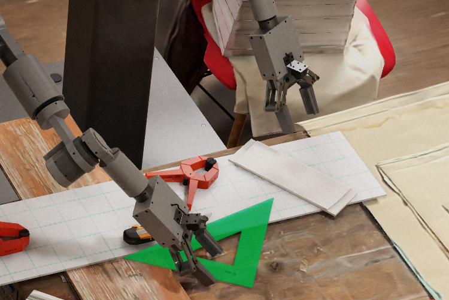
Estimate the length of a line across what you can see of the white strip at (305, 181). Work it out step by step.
Real size ~ 21.5 cm
Opposite edges: (245, 152), (340, 199)
Size in the image = sqrt((340 - 245)**2 + (199 - 152)**2) = 106 px
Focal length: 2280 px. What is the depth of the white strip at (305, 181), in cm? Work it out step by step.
Depth = focal length * real size / size in the image = 2280 * 21.5 / 106 = 462.5 cm
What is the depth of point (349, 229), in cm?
436.4
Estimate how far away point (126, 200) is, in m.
4.319
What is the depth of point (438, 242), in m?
4.364
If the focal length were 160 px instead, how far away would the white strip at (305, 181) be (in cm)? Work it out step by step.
Depth = focal length * real size / size in the image = 160 * 21.5 / 106 = 32.5 cm
